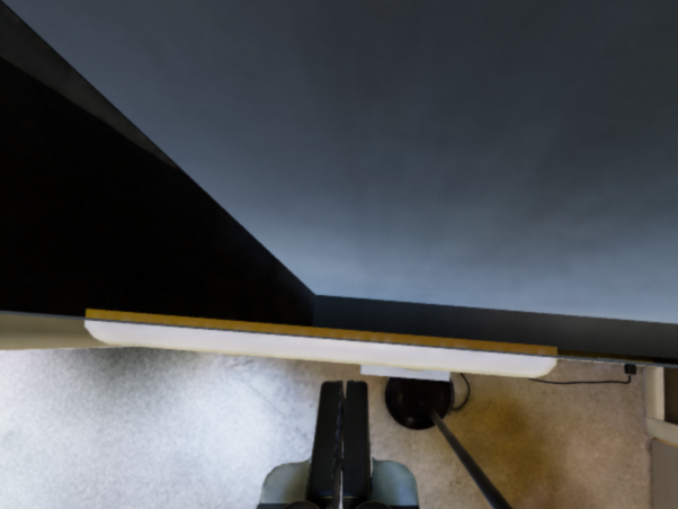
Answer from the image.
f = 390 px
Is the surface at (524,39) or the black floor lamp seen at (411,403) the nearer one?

surface at (524,39)

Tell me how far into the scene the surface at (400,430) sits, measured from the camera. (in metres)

1.207

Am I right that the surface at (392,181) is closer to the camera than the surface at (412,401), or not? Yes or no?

Yes

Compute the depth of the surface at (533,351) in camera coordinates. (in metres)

0.085

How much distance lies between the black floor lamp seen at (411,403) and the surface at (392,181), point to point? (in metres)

1.016

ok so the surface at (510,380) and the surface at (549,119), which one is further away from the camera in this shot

surface at (510,380)

